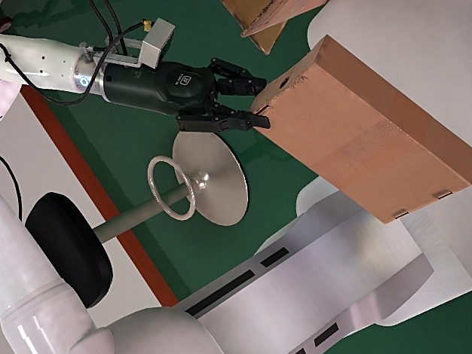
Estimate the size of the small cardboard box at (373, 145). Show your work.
True size ≈ 25.2 cm
Endpoints: (282, 74), (441, 198)
Apparent size = sqrt((441 - 282)^2 + (198 - 74)^2) = 202 px
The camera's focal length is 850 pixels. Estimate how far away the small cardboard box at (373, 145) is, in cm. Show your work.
Depth = focal length * true size / apparent size = 850 * 25.2 / 202 = 106.0 cm
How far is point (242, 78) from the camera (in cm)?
113.6
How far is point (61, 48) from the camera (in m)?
1.205
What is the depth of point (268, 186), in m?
2.815
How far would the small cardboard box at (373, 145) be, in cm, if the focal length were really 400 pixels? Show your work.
Depth = focal length * true size / apparent size = 400 * 25.2 / 202 = 49.9 cm
